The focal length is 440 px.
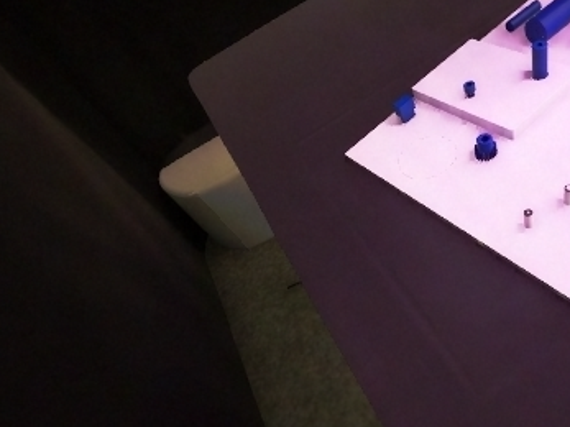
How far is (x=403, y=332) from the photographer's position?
0.351 meters

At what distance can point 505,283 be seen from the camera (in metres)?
0.334

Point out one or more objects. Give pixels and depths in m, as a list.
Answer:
- large blue cylinder (569,12): 0.468 m

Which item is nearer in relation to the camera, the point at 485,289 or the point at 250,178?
the point at 485,289

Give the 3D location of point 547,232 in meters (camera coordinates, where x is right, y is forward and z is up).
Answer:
(0.222, 0.338, -0.015)

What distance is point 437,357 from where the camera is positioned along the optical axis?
32.4 cm

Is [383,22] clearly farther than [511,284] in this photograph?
Yes

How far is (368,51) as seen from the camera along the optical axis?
652mm

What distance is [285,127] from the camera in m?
0.622

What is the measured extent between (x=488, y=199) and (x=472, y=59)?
20.8 centimetres

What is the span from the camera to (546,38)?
47.1 cm

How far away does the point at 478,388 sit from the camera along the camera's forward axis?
0.966 feet

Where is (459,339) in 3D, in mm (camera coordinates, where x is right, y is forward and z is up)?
(138, 324, -100)

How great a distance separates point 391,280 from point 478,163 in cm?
15.1

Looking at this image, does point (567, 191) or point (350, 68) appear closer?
point (567, 191)

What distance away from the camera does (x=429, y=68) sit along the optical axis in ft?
1.851

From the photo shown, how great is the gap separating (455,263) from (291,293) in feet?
3.606

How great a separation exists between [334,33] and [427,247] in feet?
1.527
